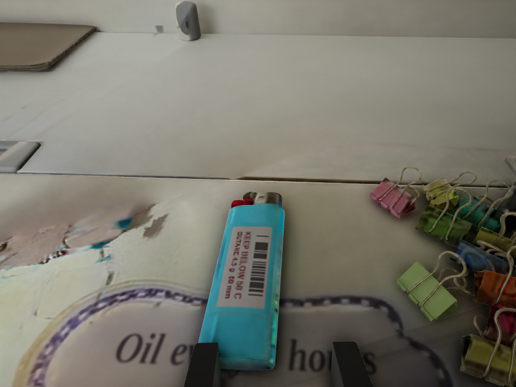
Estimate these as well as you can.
The straight-line distance between the gripper tips and the blue lighter at 227,314 is 2.3 cm.
Distance from the claw tips to the rose binder clip at 403,202 is estimated at 9.7 cm.
Distance from the fingertips to the green binder clip at 444,227: 9.7 cm.
The spot at pixel 356,215 is at a depth of 16.9 cm.
